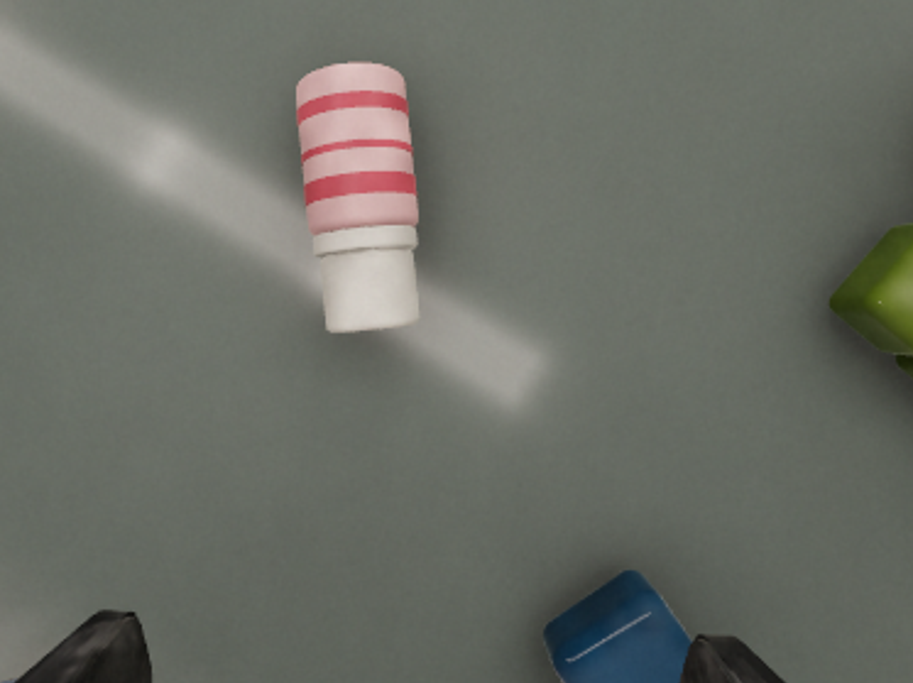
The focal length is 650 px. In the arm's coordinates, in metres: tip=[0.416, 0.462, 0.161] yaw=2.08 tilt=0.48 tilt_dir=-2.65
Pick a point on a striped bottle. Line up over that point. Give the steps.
Striped bottle: at (341, 211)
Where the gripper would land: (412, 457)
Offset right in the picture ~ -0.020 m
Offset up in the picture ~ 0.072 m
Picture right, in the arm's axes = (cos(yaw), sin(yaw)) = (cos(2.08), sin(2.08)) = (-0.487, 0.873)
Picture up, in the arm's axes = (-sin(yaw), cos(yaw)) = (-0.873, -0.487)
Move = offset right * picture right + offset up * picture up = -0.020 * (-0.487, 0.873) + 0.072 * (-0.873, -0.487) = (-0.053, -0.053) m
Target = tip + move = (0.416, 0.462) + (-0.053, -0.053) = (0.363, 0.409) m
Distance to move = sqrt((-0.053)**2 + (-0.053)**2) = 0.075 m
Lined up before moving (within 0.02 m)? 0.075 >= 0.02, so no
